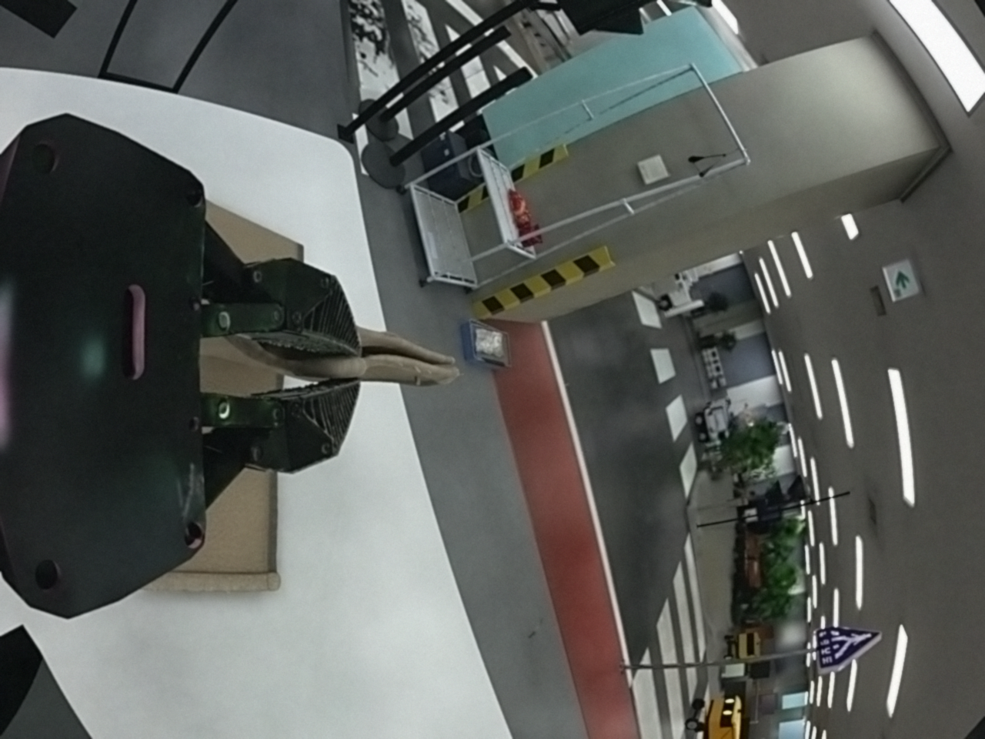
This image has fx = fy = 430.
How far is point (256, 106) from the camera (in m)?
1.366
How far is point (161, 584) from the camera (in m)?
0.247
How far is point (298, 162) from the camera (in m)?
0.520
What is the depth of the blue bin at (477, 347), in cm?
228.0
